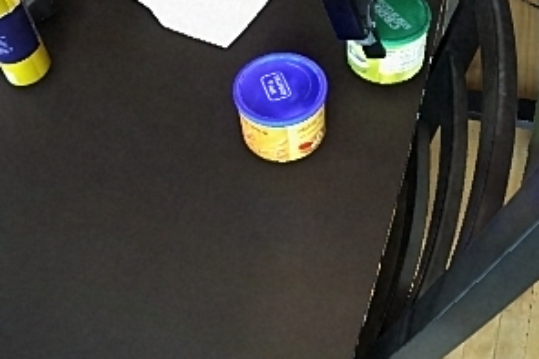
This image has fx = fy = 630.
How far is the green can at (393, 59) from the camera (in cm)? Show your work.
Real size ≈ 7.8 cm
Opposite edges: (349, 64), (424, 57)
Size in pixels = √((424 − 349)² + (64 − 57)²) = 75 px
Distance = focal length × real size / size in pixels = 630 × 7.8 / 75 = 65.5 cm
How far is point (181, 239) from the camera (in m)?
0.560
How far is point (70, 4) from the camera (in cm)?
80.5
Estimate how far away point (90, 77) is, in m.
0.710
